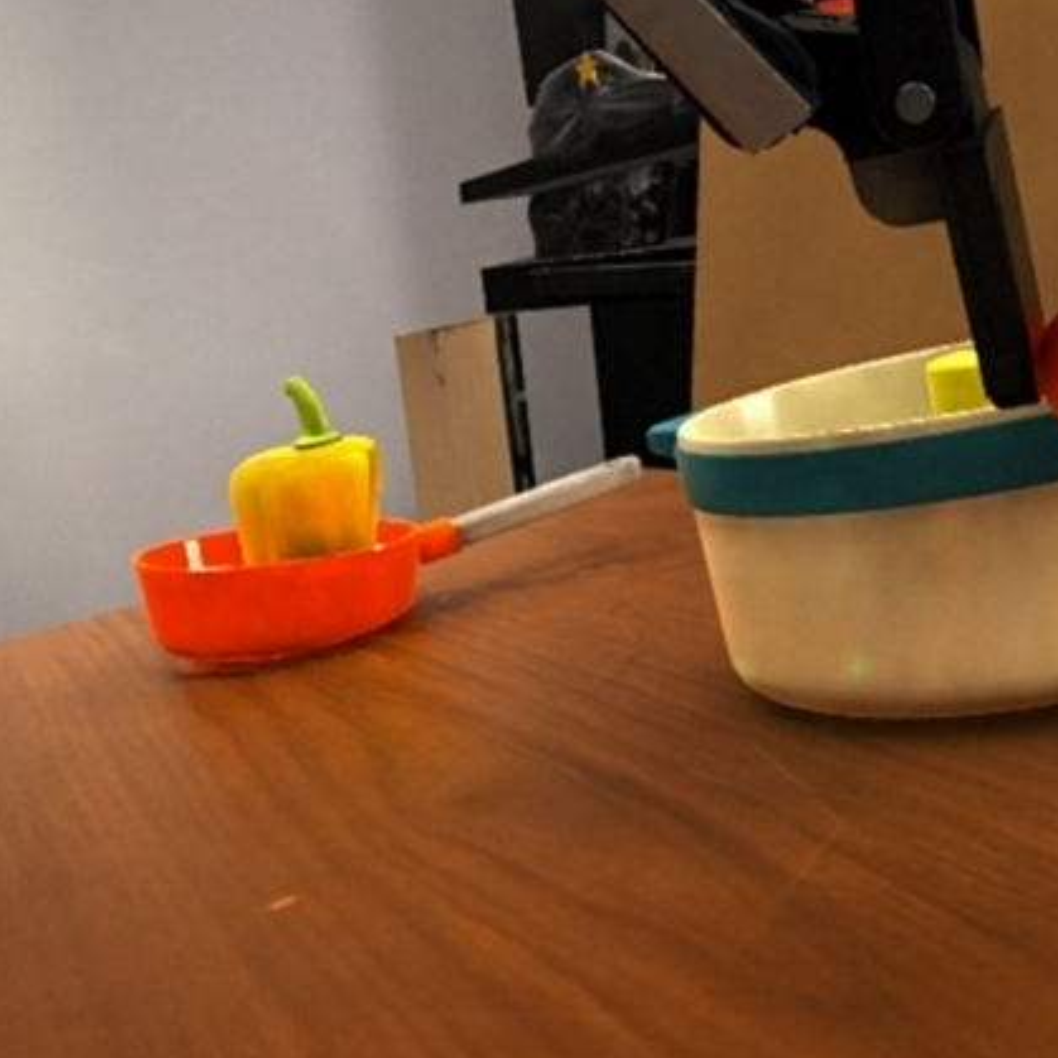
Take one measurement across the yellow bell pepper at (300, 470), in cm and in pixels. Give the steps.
Physical size ≈ 4.3 cm
Edges: (234, 470), (380, 470)
Size in pixels = 380 - 234 = 146 px
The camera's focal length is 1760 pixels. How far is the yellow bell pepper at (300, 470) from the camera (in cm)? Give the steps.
Distance from the camera = focal length · physical size / size in pixels = 1760 · 4.3 / 146 = 51.8 cm
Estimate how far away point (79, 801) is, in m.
0.40
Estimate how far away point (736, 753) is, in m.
0.33
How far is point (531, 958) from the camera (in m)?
0.26
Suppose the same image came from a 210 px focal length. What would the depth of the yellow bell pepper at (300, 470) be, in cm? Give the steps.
Distance from the camera = focal length · physical size / size in pixels = 210 · 4.3 / 146 = 6.2 cm
